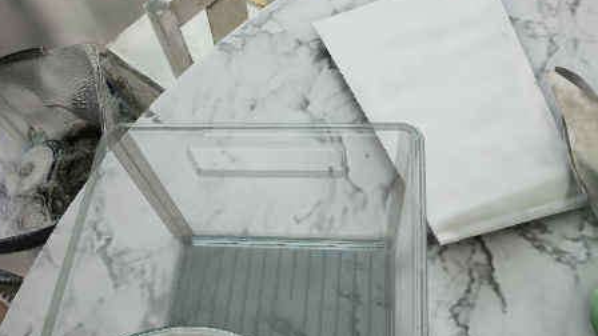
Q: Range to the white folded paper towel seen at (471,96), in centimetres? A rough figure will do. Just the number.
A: 39
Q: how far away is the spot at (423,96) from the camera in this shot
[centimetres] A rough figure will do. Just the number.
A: 40
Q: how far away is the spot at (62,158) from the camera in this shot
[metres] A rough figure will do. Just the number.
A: 1.28
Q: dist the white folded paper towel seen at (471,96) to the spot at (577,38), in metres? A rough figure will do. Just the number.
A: 0.11
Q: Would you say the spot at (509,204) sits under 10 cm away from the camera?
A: no
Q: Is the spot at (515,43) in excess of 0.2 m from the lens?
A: yes
